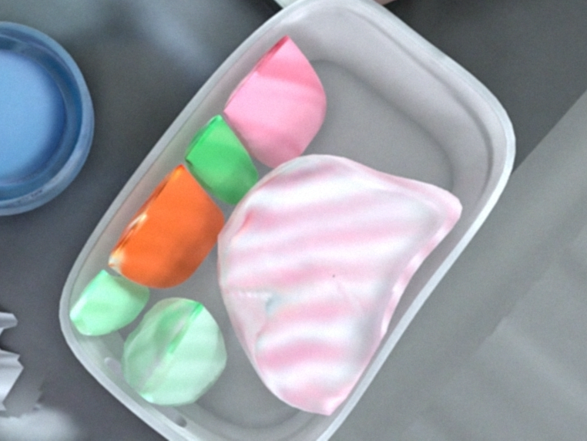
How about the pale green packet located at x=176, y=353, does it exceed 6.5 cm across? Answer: No
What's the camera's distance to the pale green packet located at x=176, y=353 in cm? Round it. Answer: 64 cm
